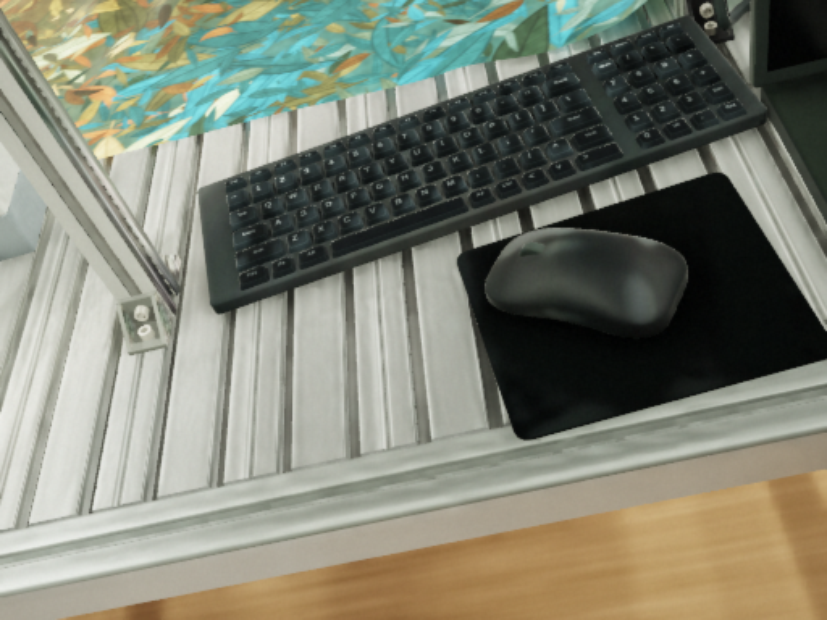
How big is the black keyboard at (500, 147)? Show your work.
Physical span ≈ 37.5 cm
Edges: (203, 252), (733, 66)
Apparent span = sqrt((733 - 203)^2 + (252 - 66)^2) = 562 px
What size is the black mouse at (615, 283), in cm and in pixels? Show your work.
Physical span ≈ 11.0 cm
Edges: (497, 258), (681, 297)
Apparent span = sqrt((681 - 497)^2 + (297 - 258)^2) = 188 px
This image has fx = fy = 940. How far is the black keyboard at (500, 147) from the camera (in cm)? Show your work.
Depth = focal length * physical span / apparent span = 940 * 37.5 / 562 = 62.7 cm
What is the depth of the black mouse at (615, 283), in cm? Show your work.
Depth = focal length * physical span / apparent span = 940 * 11.0 / 188 = 55.0 cm
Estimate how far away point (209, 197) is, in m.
0.672
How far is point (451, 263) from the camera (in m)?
0.591
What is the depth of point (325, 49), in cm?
79.8
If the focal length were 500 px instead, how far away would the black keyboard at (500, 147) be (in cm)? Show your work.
Depth = focal length * physical span / apparent span = 500 * 37.5 / 562 = 33.4 cm
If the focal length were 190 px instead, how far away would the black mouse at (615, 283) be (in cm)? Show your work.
Depth = focal length * physical span / apparent span = 190 * 11.0 / 188 = 11.1 cm
